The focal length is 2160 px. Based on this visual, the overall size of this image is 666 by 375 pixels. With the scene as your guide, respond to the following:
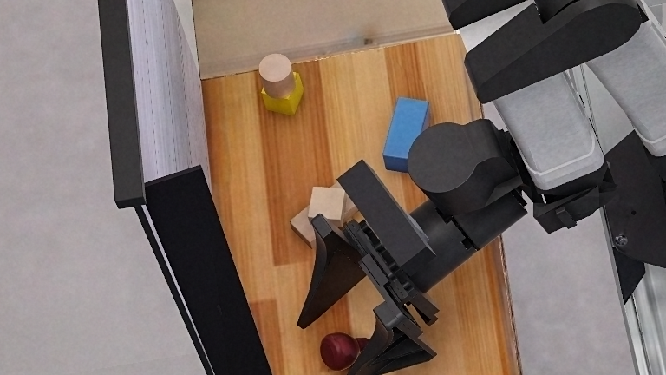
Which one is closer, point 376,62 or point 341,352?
point 341,352

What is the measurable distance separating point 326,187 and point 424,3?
0.202 metres

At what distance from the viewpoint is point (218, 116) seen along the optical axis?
6.252 ft

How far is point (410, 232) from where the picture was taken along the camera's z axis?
1.598 meters

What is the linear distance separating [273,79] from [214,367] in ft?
0.965

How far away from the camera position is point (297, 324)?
180.2cm

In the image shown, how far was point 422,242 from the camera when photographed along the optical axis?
5.224ft

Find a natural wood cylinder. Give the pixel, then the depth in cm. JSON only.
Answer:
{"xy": [275, 74], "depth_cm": 185.0}

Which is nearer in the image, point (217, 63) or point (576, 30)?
point (576, 30)

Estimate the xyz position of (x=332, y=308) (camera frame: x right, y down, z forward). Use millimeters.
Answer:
(0, 101, 1805)

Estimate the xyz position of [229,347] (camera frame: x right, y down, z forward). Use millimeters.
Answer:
(-79, 122, 1649)

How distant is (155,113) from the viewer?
1.574 metres

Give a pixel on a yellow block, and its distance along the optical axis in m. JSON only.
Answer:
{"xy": [283, 104], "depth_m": 1.884}

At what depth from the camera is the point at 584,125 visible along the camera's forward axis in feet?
5.213

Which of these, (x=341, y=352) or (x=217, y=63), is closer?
(x=341, y=352)

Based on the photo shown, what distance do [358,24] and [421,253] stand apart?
0.393 m

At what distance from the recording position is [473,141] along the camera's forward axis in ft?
5.281

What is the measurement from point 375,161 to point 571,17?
476 mm

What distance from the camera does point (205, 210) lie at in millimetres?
1474
